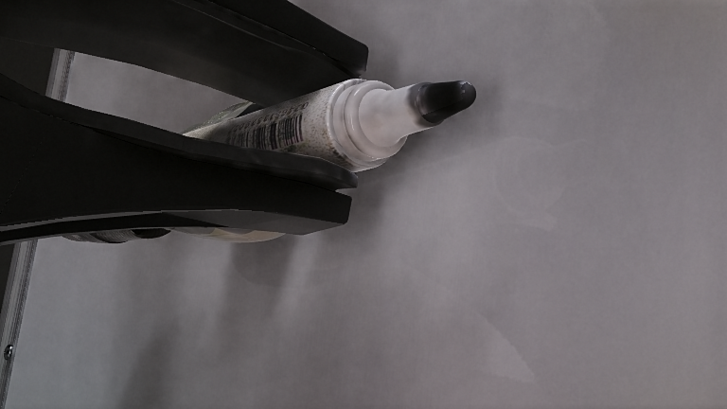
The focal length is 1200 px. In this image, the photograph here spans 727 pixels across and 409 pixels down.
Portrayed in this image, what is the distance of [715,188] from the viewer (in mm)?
149

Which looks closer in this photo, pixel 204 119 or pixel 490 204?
pixel 490 204

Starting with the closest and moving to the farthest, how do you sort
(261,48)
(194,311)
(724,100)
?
(724,100), (261,48), (194,311)

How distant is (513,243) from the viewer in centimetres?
18.0

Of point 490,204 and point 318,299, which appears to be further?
point 318,299

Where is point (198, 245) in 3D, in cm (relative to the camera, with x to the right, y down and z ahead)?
(-3.8, 0.9, 27.6)

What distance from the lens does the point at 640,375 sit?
0.498 ft

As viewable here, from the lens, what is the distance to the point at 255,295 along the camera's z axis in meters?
0.246

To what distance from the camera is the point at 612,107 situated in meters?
0.169

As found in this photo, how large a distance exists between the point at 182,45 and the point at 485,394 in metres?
0.074

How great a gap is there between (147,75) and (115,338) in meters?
0.076

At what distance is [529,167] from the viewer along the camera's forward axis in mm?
181

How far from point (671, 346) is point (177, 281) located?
6.12 inches

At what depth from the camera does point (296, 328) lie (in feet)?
0.748

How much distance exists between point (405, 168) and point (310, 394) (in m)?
0.045

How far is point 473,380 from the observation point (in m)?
0.179

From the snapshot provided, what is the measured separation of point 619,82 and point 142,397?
0.511 ft

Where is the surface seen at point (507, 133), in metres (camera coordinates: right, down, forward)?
(0.023, -0.011, 0.188)

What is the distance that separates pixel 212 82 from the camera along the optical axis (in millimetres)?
214

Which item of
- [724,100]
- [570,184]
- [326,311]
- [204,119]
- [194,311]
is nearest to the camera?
[724,100]

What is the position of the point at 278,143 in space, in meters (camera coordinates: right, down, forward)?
(-0.014, -0.010, 0.198)
